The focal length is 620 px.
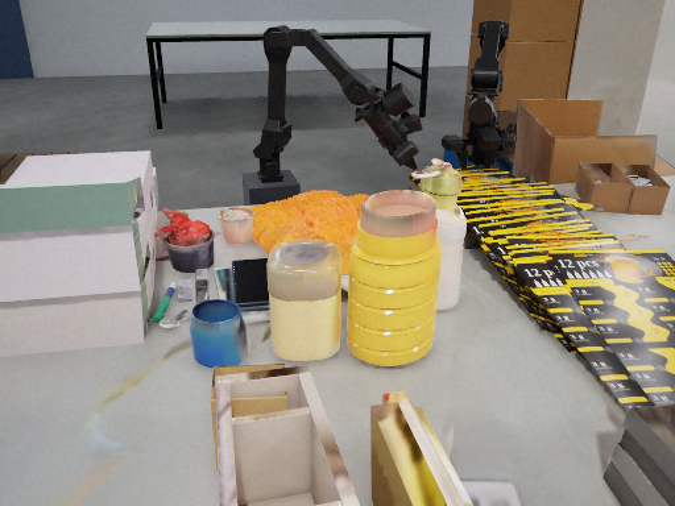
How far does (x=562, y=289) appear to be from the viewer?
1071 millimetres

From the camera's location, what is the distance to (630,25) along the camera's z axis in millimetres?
2223

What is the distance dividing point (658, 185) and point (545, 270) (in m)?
0.62

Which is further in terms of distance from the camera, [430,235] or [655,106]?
[655,106]

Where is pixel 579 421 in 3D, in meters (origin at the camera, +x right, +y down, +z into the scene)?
(0.322, 0.224, 0.823)

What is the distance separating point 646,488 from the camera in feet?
2.12

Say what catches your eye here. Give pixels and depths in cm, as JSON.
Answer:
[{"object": "desk organiser", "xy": [278, 452], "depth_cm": 66.1}, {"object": "blue cup", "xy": [220, 326], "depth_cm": 89.4}, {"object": "yellow bottle", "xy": [406, 306], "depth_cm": 88.4}, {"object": "small cardboard box", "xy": [637, 200], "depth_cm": 148.3}, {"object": "beige container", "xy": [310, 303], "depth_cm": 89.1}]

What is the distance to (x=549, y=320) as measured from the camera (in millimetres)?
1037

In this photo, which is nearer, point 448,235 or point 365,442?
point 365,442

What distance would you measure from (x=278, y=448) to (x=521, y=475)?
11.66 inches

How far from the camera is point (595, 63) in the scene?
243.7 centimetres

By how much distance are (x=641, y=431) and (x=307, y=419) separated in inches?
13.79

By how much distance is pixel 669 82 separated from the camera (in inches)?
86.08

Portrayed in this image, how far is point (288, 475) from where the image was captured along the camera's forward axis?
672 millimetres

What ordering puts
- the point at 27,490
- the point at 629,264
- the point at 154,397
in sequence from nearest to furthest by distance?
the point at 27,490
the point at 154,397
the point at 629,264

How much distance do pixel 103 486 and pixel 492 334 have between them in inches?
24.37

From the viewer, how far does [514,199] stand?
4.441 feet

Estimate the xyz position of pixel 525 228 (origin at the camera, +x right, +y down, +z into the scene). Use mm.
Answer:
(379, -49, 1249)
